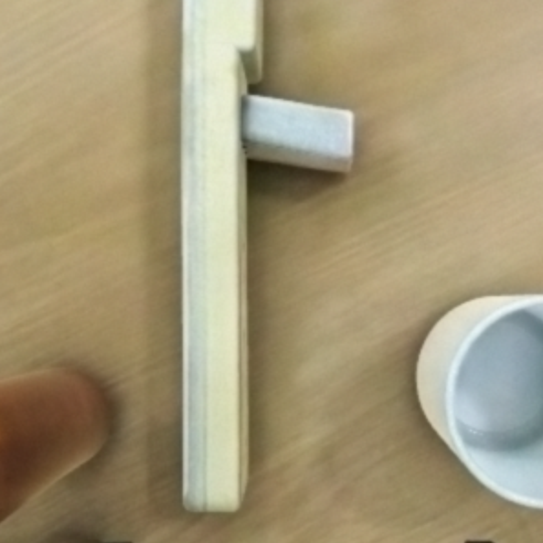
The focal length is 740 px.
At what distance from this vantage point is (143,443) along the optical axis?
14.10 inches

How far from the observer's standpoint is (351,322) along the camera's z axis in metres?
0.35

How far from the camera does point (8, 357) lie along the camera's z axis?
363 mm

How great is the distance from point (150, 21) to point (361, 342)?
0.19 metres

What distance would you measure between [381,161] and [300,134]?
0.06 m

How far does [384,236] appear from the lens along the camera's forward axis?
35.6cm

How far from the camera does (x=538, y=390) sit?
34.4 cm

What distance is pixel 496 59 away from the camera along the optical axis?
0.36 m

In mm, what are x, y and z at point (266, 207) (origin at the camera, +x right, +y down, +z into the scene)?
(-2, -31, 359)

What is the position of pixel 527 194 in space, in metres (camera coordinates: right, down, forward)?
(0.125, -0.037, 0.353)

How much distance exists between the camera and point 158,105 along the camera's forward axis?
36.4 cm

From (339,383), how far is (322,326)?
0.093 ft

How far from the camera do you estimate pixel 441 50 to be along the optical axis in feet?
1.17

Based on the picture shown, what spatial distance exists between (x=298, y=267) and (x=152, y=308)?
0.07 metres

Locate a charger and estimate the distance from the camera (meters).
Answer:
[320, 127], 0.317 meters
